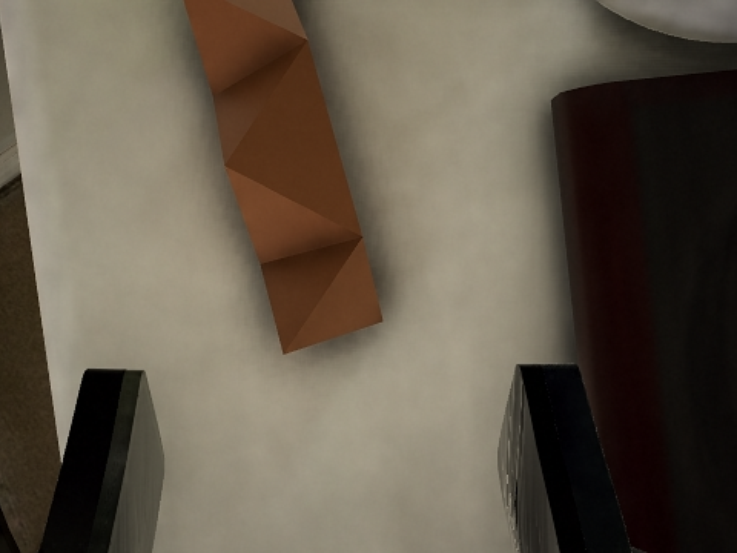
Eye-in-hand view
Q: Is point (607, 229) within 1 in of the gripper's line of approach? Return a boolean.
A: False
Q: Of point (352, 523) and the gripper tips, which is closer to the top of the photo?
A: The gripper tips
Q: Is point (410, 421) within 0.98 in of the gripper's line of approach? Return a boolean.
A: False
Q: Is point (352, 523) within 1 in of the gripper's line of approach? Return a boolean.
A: False
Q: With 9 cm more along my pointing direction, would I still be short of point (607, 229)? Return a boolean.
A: False
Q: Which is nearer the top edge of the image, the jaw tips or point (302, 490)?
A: The jaw tips
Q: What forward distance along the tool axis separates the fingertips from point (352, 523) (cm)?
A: 2.1 cm
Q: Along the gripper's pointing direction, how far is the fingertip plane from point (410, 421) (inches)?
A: 1.4 in
